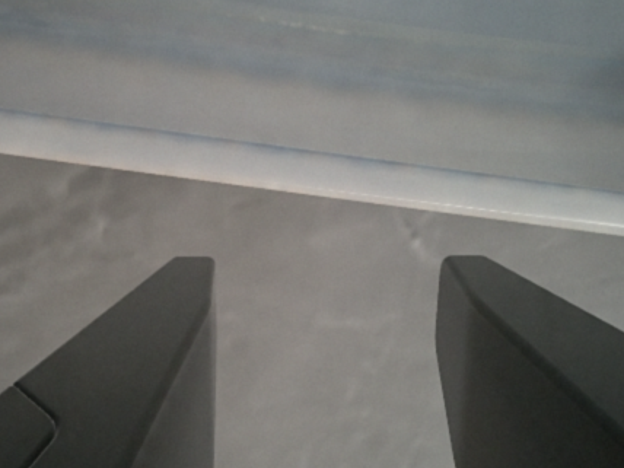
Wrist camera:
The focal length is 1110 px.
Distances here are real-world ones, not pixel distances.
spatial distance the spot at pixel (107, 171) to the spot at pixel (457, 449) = 5.0 in
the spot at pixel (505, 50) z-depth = 8.3 in
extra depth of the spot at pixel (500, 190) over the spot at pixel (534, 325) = 2.5 in
